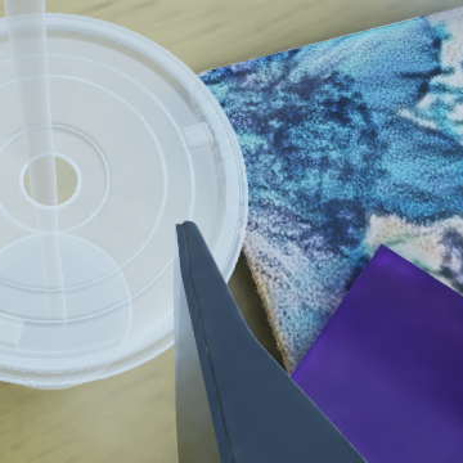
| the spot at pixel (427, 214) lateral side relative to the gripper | right |
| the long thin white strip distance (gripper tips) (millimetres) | 47 |
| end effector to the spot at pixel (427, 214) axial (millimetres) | 187 |
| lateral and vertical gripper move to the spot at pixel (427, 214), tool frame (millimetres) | right 123 and down 95 |
